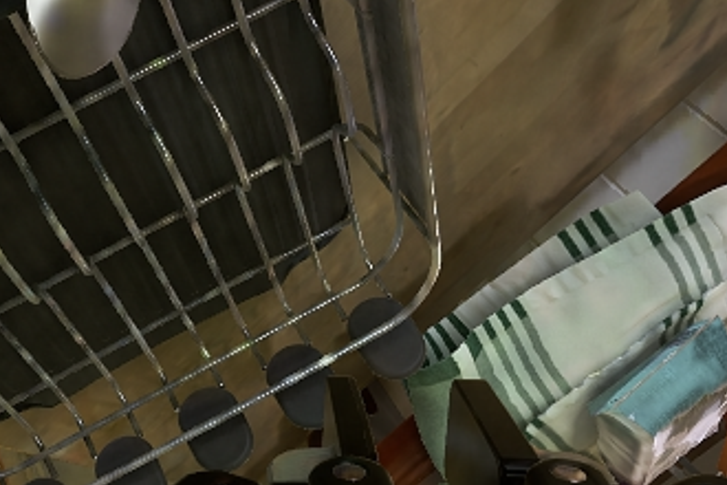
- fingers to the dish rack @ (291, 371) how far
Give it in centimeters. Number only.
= 36.2
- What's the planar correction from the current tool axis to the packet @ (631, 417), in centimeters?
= 21.2 right, then 16.1 down
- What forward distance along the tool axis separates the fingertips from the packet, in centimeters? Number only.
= 33.6
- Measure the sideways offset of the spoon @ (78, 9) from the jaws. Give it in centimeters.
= 7.6 left
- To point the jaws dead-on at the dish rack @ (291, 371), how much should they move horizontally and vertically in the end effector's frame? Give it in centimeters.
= 0.5 left, then 12.9 down
